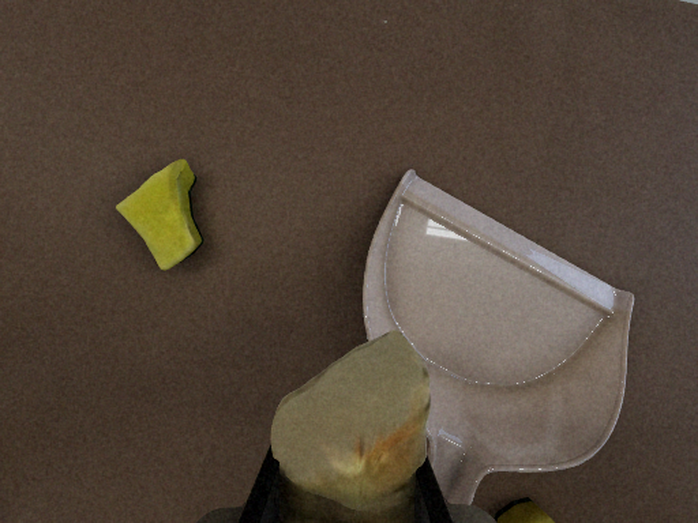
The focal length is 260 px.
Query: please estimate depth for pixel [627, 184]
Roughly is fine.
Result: Roughly 23 cm
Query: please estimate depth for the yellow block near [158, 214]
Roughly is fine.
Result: Roughly 20 cm
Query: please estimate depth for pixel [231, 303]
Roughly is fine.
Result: Roughly 22 cm
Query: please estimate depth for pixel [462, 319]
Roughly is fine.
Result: Roughly 22 cm
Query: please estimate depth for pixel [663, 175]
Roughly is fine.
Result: Roughly 24 cm
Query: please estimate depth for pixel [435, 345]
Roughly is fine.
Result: Roughly 22 cm
